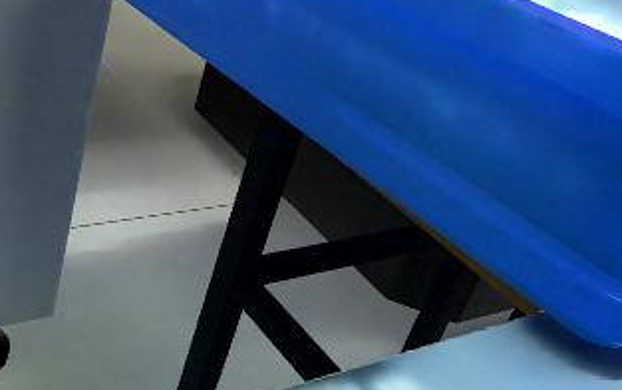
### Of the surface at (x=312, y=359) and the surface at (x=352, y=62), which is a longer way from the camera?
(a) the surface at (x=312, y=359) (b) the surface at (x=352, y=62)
(a) the surface at (x=312, y=359)

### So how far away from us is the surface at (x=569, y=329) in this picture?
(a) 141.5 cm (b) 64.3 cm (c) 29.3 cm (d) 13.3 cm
(c) 29.3 cm

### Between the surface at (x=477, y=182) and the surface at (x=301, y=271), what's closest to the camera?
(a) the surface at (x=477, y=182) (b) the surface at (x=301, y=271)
(a) the surface at (x=477, y=182)

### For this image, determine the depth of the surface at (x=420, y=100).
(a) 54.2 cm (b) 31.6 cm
(b) 31.6 cm

